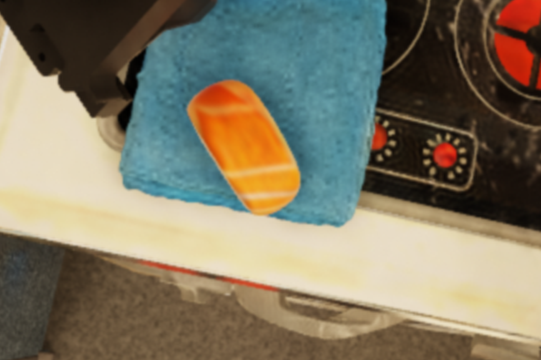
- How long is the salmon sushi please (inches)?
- 2.3 in.
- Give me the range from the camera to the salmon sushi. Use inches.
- 10.5 in, roughly.
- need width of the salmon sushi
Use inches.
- Around 1.1 in, I'd say.
